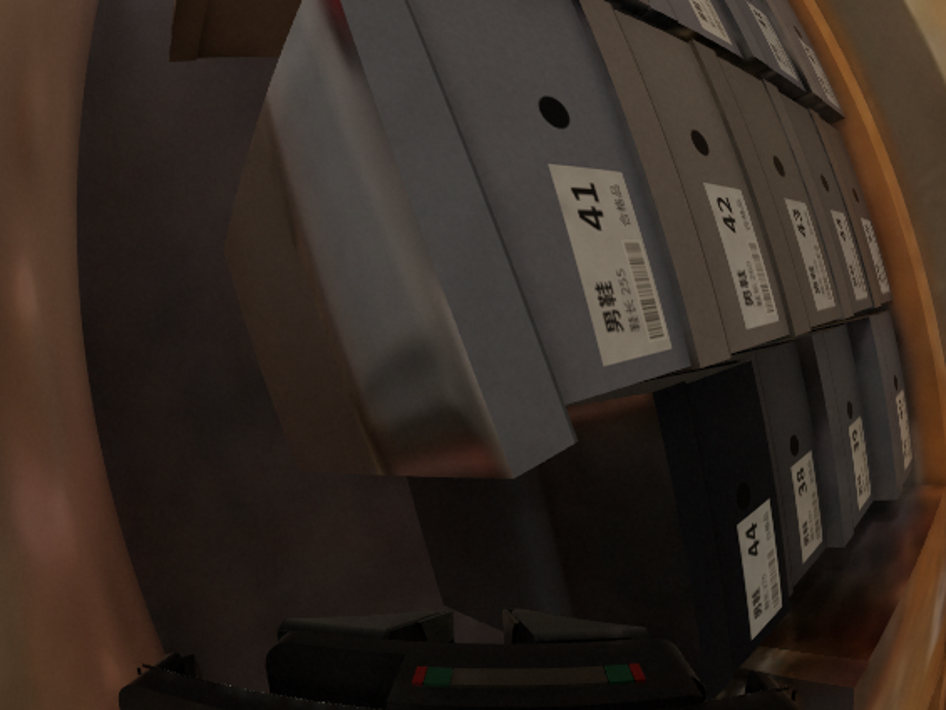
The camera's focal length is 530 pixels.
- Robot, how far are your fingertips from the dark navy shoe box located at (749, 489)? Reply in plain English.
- The distance separating the dark navy shoe box located at (749, 489) from the fingertips is 21.7 cm.
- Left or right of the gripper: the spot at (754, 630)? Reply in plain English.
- With respect to the fingers, the spot at (754, 630) is located on the right.
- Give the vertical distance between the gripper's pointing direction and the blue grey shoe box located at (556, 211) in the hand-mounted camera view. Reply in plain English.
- The up/down offset of the blue grey shoe box located at (556, 211) from the tool axis, in the gripper's frame, is 14.6 cm up.
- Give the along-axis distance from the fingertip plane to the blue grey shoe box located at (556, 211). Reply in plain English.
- Projected onto the approach axis, the distance from the fingertips to the blue grey shoe box located at (556, 211) comes to 4.0 cm.
